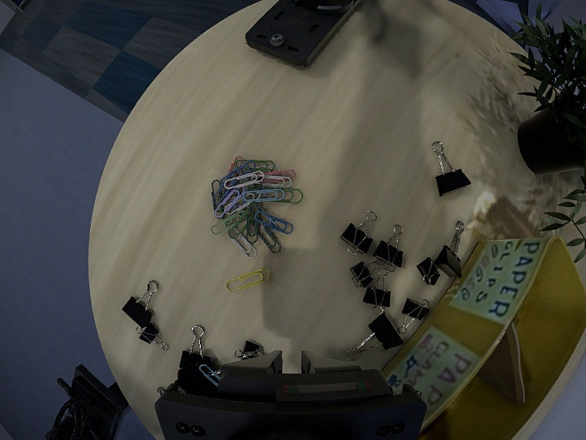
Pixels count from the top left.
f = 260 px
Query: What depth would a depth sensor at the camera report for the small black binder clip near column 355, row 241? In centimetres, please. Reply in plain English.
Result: Roughly 20.3cm.
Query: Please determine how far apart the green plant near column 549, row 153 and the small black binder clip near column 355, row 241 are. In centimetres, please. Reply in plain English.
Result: The distance is about 24.2cm.
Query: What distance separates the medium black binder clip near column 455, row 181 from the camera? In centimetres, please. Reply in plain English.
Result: Depth: 20.4cm.
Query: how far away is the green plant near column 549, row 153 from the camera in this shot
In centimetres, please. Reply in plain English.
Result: I'd say 17.0cm.
